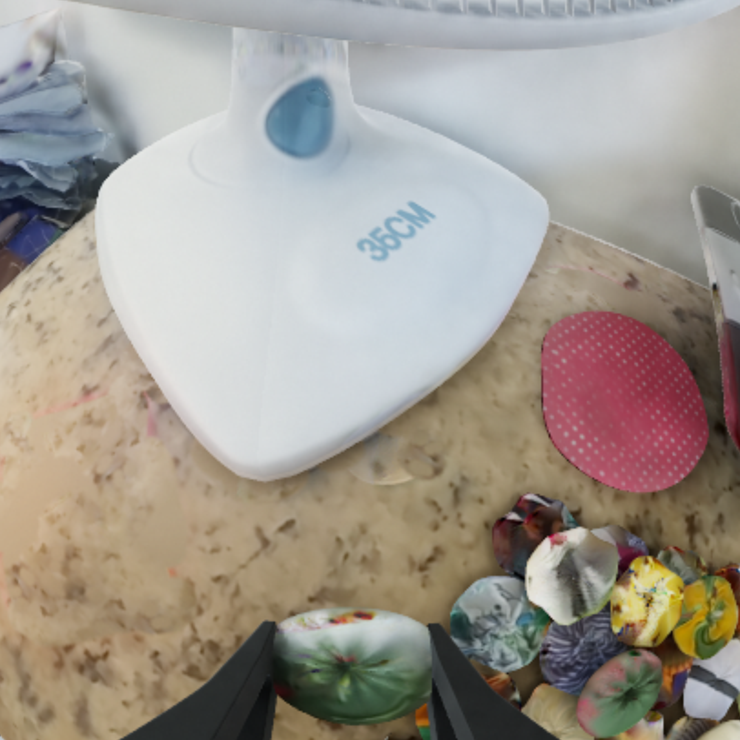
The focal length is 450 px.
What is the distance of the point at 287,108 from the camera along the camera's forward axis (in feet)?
0.570

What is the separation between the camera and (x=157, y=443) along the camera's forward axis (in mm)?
176

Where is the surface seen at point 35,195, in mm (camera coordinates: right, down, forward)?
(-381, -187, 377)

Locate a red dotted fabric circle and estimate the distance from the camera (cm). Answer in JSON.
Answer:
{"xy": [589, 398], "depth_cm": 19.1}

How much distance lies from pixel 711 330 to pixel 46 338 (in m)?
0.395

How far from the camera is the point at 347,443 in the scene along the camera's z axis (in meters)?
0.175

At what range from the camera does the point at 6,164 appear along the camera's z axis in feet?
1.186

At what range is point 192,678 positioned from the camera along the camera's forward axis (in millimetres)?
126

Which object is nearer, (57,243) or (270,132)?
(270,132)

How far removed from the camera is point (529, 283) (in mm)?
235

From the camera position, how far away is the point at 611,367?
201 millimetres

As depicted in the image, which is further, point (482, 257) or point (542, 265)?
point (542, 265)

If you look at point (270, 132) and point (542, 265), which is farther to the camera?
point (542, 265)

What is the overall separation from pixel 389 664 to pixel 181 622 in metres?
0.090

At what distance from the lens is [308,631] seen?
98mm

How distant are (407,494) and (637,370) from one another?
5.23 inches

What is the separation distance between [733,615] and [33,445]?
1.053 ft

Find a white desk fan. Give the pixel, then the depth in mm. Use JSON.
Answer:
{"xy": [248, 228], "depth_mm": 180}

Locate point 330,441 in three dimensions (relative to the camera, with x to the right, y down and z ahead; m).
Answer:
(-0.014, 0.027, 0.164)
